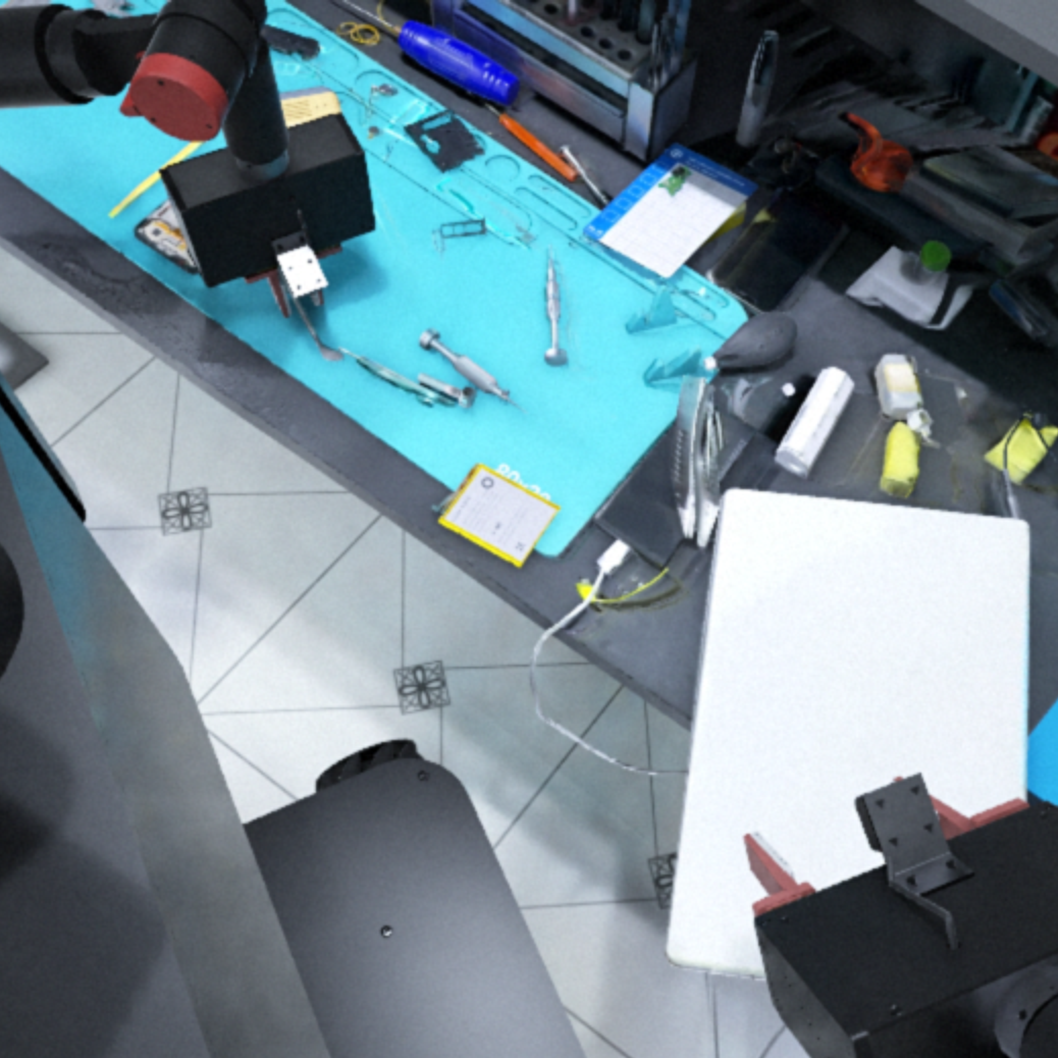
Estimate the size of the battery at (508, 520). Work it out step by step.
True size ≈ 7.9 cm
Edge pixels: (457, 491), (539, 537)
Size in the image = sqrt((539 - 457)^2 + (537 - 491)^2) = 94 px
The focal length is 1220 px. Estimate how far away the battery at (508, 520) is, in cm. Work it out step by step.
Depth = focal length * true size / size in the image = 1220 * 7.9 / 94 = 102.5 cm
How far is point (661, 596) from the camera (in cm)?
98.8
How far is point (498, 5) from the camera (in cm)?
112.3
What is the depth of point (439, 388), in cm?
102.4
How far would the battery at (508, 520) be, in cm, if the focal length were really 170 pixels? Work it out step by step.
Depth = focal length * true size / size in the image = 170 * 7.9 / 94 = 14.3 cm
